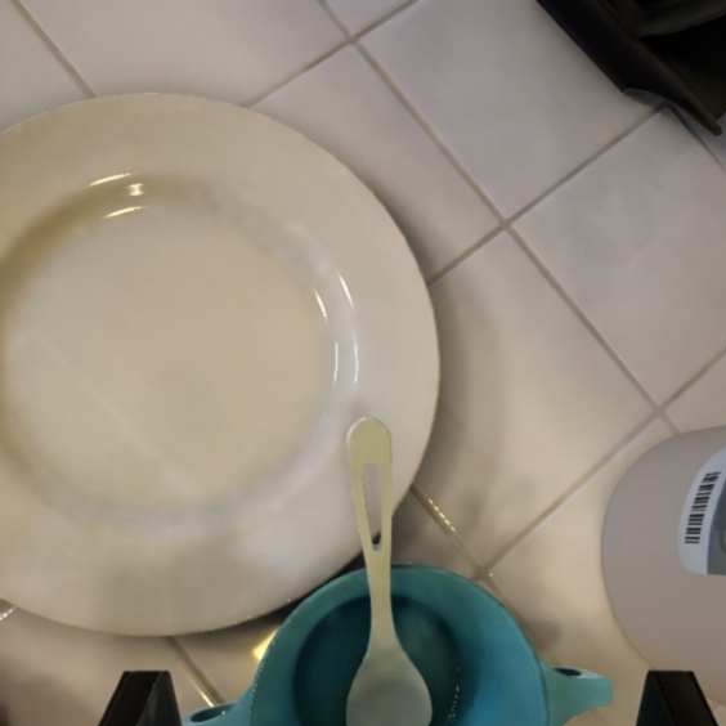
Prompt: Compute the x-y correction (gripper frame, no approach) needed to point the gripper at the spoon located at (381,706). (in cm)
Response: The sideways and vertical offset from the gripper's axis to the spoon located at (381,706) is 1.2 cm to the left and 11.4 cm down.

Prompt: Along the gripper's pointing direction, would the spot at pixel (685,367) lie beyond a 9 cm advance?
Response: yes

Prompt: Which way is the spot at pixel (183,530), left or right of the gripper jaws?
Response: To center on the spot at pixel (183,530), the arm must translate left.

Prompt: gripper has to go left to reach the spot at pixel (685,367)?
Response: no

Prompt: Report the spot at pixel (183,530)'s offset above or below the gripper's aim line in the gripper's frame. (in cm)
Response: The up/down move of the end effector in its own frame that lines it up with the spot at pixel (183,530) is 5.2 cm down.

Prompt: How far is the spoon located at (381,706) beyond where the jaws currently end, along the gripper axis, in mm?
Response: Ignoring sideways offset, the spoon located at (381,706) is ahead of the fingertips along the tool axis by 89 mm.

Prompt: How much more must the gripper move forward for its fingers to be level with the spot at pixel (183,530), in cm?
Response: To be level with the spot at pixel (183,530), the gripper must still advance 11.6 cm.

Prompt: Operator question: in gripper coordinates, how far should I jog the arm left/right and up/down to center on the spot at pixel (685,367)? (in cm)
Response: The in-plane displacement from the gripper axis to the spot at pixel (685,367) amounts to 12.8 cm to the right and 2.0 cm down.

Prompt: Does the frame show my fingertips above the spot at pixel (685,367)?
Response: No.

